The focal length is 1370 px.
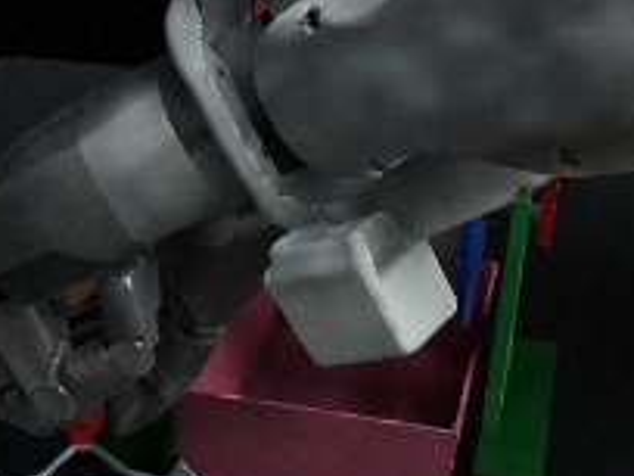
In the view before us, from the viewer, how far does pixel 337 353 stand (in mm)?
418

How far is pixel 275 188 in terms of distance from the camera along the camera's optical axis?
1.334ft

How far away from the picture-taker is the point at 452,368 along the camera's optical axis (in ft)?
2.34

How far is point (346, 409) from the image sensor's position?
666 millimetres

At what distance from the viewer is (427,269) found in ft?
1.33

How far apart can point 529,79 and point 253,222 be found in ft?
0.55

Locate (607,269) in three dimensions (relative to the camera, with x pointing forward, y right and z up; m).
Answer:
(0.869, 0.187, -0.020)

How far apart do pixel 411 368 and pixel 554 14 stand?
419 mm

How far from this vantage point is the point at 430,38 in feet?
1.09

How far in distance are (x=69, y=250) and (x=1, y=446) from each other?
0.25 metres

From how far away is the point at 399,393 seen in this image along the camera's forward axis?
68.4 centimetres

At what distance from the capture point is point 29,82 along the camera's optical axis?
1.15m

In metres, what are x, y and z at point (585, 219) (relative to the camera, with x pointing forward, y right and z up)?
(0.948, 0.188, 0.013)

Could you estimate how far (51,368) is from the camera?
435mm

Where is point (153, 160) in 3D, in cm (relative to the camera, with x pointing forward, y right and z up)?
(40.7, -4.7, 2.2)
